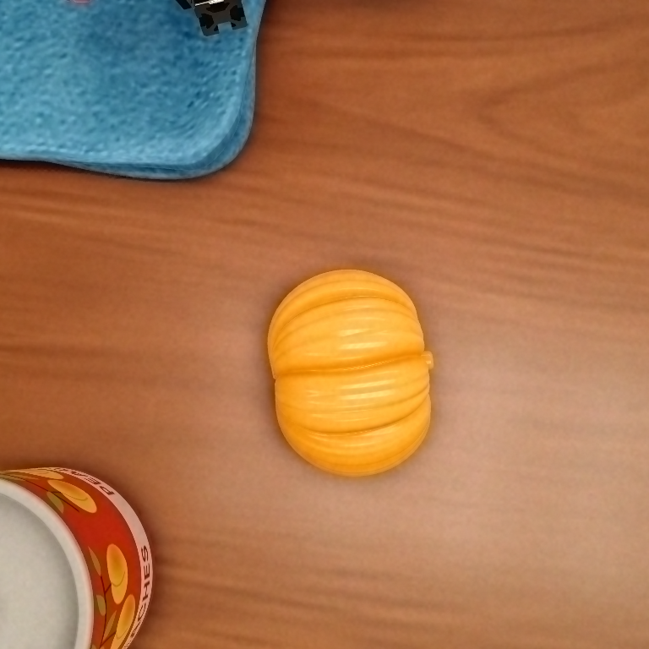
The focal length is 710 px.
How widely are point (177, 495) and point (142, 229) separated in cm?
8.4

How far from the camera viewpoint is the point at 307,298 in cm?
19.8

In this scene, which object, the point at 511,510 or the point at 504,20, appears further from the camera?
the point at 504,20

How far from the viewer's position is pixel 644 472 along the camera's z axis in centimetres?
20.9

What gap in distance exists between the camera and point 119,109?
0.721ft

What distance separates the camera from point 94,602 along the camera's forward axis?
0.517 feet

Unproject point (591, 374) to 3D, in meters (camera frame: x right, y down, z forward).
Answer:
(0.081, 0.015, 0.214)

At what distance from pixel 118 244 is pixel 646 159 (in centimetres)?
17.1

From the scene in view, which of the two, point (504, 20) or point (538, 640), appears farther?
point (504, 20)

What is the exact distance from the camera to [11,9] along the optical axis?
0.228m

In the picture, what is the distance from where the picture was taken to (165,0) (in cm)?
22.6

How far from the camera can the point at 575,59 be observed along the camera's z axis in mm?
231

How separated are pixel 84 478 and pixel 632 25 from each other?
0.734 ft

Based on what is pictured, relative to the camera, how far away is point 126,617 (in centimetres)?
18.1

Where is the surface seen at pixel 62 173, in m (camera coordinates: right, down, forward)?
(-0.086, -0.049, 0.231)

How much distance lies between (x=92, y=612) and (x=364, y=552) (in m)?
0.082

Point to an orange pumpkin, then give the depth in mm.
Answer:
(367,374), 187 mm
